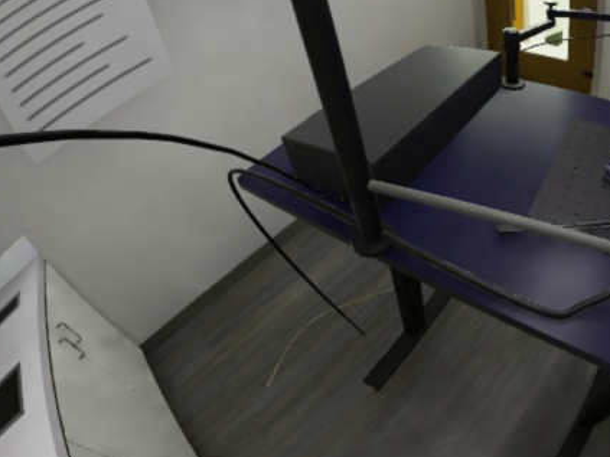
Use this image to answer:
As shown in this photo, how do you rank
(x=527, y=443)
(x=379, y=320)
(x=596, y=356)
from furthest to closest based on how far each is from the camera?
(x=379, y=320), (x=527, y=443), (x=596, y=356)

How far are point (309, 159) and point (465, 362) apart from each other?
44.78 inches

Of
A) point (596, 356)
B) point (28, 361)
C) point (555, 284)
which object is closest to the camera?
point (596, 356)

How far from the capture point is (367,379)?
1257mm

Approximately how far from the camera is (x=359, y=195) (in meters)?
0.387

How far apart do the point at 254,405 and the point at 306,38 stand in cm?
147.7

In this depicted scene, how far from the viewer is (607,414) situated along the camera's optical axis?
65.9 centimetres

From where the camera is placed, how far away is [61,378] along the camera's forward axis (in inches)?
30.74

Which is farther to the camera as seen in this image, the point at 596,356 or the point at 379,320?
the point at 379,320

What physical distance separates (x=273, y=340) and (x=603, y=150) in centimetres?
151.0

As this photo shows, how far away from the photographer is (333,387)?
135.5 cm

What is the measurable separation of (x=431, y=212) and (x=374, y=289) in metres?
1.234

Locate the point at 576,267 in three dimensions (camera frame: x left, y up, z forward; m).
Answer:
(-0.314, -0.050, 0.320)

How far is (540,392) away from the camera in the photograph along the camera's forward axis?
3.346 feet

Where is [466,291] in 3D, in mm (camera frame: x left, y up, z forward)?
(-179, -73, 360)

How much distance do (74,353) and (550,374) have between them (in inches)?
68.31

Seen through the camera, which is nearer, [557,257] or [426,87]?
[557,257]

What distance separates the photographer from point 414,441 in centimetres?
108.5

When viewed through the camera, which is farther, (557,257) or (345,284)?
(345,284)

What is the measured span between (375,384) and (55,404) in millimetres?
1081

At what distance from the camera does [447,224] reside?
43.8 cm

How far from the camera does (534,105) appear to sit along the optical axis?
0.570 meters

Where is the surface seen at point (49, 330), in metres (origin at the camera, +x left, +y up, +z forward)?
(0.836, -0.332, 0.901)
